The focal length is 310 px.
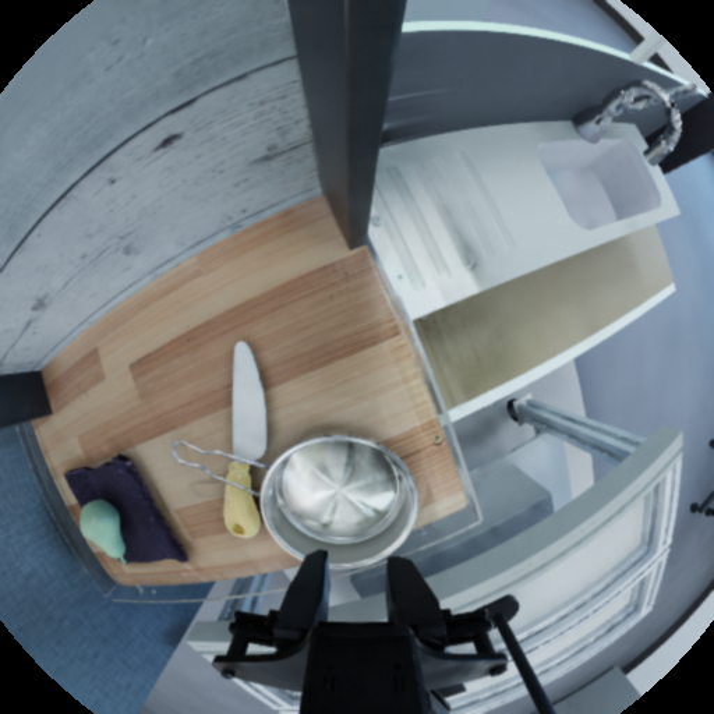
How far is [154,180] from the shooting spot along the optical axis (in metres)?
0.097

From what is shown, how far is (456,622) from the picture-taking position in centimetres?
8.1

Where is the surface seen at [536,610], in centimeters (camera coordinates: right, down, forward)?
(24.2, 34.2, 26.0)

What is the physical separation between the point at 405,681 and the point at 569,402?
90.4 cm

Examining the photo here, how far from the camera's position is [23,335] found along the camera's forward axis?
12.4 centimetres

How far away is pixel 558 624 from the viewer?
0.231 meters

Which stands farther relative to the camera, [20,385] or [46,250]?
[20,385]

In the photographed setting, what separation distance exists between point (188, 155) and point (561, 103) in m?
0.259

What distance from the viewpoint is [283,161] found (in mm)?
131

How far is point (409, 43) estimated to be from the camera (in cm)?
8.1

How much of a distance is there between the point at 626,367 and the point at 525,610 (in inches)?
33.48

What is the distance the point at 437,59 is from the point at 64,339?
0.325 meters

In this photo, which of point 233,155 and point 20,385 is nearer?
point 233,155

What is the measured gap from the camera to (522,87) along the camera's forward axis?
0.121 m

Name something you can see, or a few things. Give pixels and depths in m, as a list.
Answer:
- dark purple folded towel (147, 537): 0.187 m
- knife (250, 433): 0.185 m
- silver metal pan (340, 504): 0.194 m
- green toy pear (102, 520): 0.157 m

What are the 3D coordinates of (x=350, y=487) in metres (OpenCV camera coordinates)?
(-0.004, 0.088, 0.193)

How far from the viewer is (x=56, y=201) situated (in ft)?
0.222

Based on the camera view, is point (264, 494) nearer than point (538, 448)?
Yes
